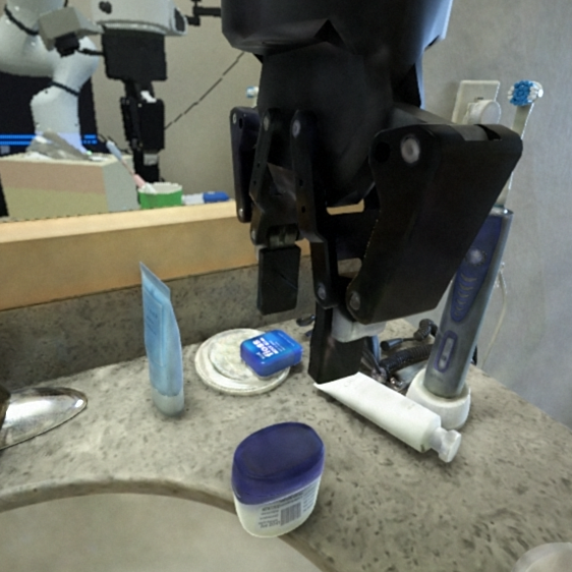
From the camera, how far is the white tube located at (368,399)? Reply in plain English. Somewhere near 310 mm.
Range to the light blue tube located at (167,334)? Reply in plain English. The light blue tube located at (167,334) sits about 262 mm away.
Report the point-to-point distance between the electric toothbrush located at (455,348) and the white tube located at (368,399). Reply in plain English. 76 mm
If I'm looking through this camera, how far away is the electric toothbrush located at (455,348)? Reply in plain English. That's 294 mm.
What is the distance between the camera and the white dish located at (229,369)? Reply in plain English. I'd estimate 345 mm.
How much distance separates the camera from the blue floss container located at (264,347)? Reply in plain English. Close to 352 mm.
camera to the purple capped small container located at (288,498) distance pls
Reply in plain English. The camera is 216 mm from the purple capped small container located at (288,498).
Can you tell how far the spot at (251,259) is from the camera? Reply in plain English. Maybe 379 mm.
